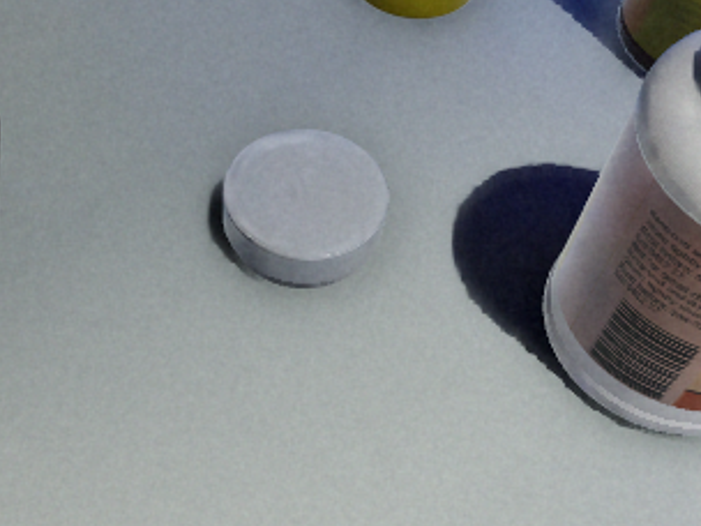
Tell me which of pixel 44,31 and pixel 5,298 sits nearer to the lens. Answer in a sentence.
Pixel 5,298 is nearer.
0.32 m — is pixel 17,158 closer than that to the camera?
Yes
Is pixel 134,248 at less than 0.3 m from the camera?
Yes
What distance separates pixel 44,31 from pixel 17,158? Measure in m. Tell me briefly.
Close to 0.048 m.
